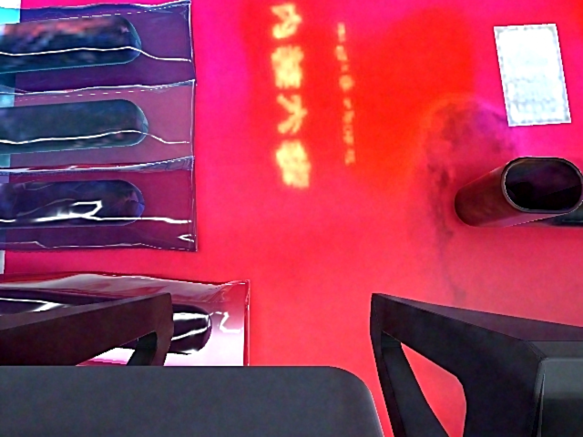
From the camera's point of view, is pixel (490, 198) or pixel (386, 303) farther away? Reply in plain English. Measured from the camera, the farther of pixel (386, 303) and pixel (490, 198) is pixel (490, 198).
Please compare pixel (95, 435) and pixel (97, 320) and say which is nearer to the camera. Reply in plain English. Measured from the camera, the closer of pixel (95, 435) and pixel (97, 320) is pixel (95, 435).
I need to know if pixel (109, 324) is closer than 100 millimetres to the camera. yes
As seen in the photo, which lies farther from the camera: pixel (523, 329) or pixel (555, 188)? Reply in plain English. Between pixel (523, 329) and pixel (555, 188), the greater distance from the camera belongs to pixel (555, 188).
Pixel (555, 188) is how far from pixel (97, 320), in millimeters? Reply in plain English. Going straight from pixel (97, 320) to pixel (555, 188) covers 180 millimetres.
